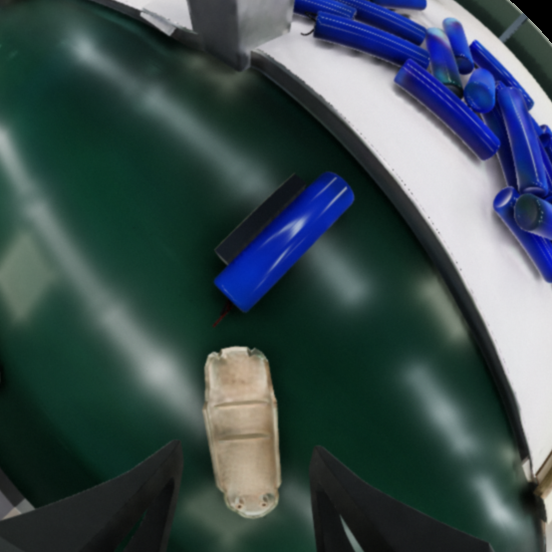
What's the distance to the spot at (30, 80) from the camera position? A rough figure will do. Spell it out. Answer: Eleven centimetres
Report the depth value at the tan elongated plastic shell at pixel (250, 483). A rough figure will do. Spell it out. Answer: Eleven centimetres
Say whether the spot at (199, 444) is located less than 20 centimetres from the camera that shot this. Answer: Yes
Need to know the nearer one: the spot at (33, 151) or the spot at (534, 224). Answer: The spot at (534, 224)
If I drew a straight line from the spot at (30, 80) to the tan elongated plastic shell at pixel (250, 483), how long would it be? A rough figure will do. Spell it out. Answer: Thirty-one centimetres
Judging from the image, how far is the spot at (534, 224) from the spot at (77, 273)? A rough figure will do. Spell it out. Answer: Twenty-two centimetres
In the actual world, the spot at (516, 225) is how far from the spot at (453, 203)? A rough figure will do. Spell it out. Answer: Four centimetres
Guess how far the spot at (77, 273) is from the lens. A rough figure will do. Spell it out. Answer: Eleven centimetres
